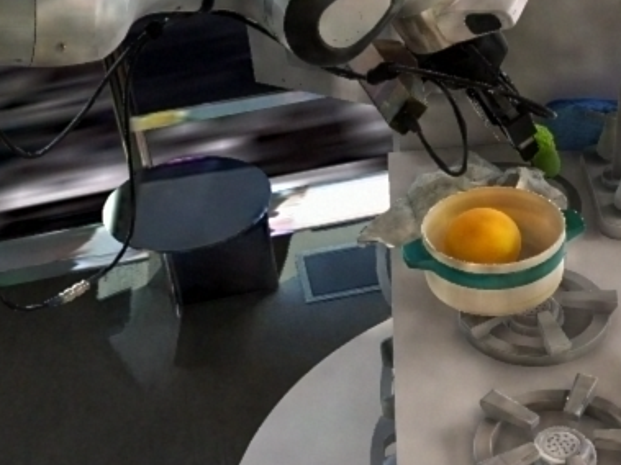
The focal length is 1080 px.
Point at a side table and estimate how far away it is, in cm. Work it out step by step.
Pixel: (184, 220)
Endpoints: (195, 157), (206, 301)
Size in the image = sqrt((206 - 195)^2 + (301 - 157)^2) = 144 px
Actual size: about 40.1 cm
Depth = focal length * actual size / size in the image = 1080 * 40.1 / 144 = 300.8 cm
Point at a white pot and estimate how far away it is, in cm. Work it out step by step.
Pixel: (456, 292)
Endpoints: (424, 217), (560, 280)
Size in the image = sqrt((560 - 424)^2 + (280 - 217)^2) = 150 px
Actual size: about 13.0 cm
Depth = focal length * actual size / size in the image = 1080 * 13.0 / 150 = 93.6 cm
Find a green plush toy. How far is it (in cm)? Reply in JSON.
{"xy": [546, 144], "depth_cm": 110.2}
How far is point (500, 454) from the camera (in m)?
0.799
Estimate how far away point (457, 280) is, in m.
0.904
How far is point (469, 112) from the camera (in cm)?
117.8
